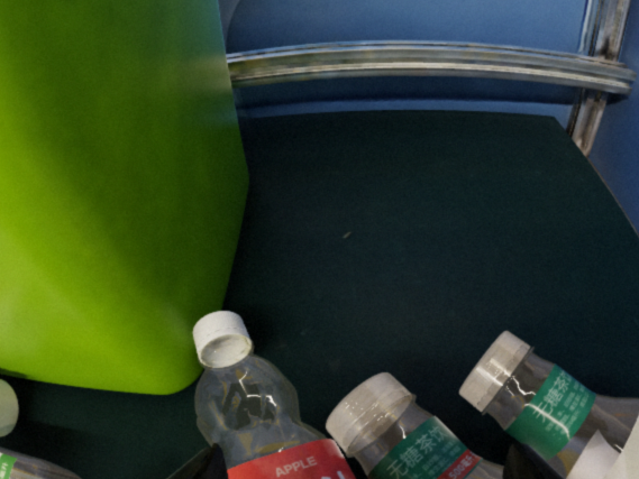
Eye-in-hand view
> Point x=386, y=118 and point x=454, y=275: which one is nearer to the camera?
point x=454, y=275
> Point x=441, y=82 and point x=456, y=257: which one is nearer to the camera?
point x=456, y=257
> Point x=161, y=235 and point x=595, y=84: which one is nearer to the camera?
point x=161, y=235
> Quick sanity check: point x=308, y=344 more than 500 mm out from the camera?
no
